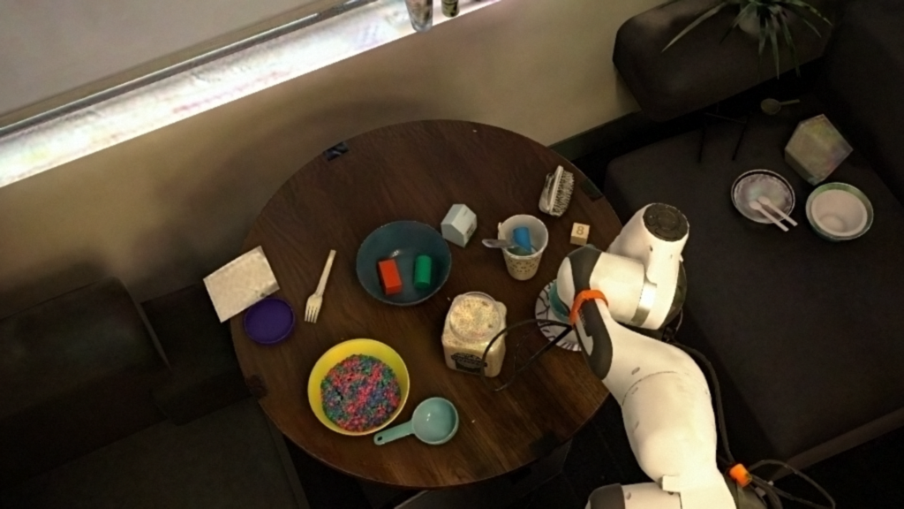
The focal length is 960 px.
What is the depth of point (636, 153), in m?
2.755
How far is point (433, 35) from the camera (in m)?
2.406
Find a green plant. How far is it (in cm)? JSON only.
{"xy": [757, 18], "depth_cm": 257.8}
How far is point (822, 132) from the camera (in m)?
2.689
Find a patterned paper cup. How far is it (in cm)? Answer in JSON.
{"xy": [522, 270], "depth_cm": 175.0}
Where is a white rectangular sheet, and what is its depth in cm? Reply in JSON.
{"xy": [259, 283], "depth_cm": 181.9}
